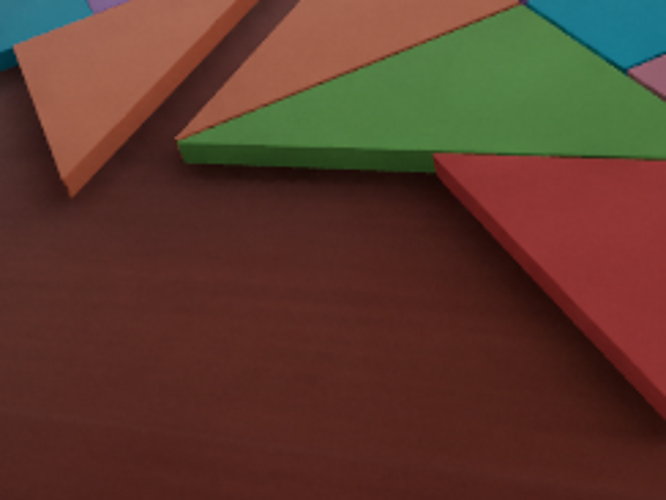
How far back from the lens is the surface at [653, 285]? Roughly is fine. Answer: 17 cm.
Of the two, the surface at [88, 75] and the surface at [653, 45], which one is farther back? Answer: The surface at [88, 75].
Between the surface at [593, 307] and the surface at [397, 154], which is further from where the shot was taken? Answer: The surface at [397, 154].
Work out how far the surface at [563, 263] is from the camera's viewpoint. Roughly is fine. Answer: 18 cm.
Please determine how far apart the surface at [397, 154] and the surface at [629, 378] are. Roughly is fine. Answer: 7 cm.
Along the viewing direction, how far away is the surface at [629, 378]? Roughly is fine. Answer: 16 cm.
